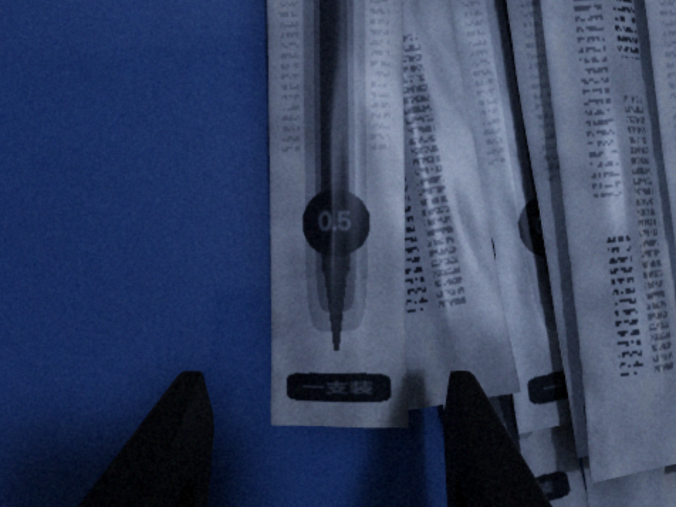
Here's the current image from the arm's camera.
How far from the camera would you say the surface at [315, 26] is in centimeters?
About 12.7 cm.
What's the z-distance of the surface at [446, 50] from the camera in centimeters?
I'd say 12.7 cm.
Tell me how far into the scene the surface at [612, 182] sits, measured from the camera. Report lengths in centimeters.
I'd estimate 12.4 cm.
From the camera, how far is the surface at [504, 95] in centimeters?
13.1 cm, roughly.
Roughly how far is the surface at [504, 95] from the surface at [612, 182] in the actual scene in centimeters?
About 2.6 cm.
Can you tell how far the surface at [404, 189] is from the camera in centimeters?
It's roughly 12.6 cm from the lens.
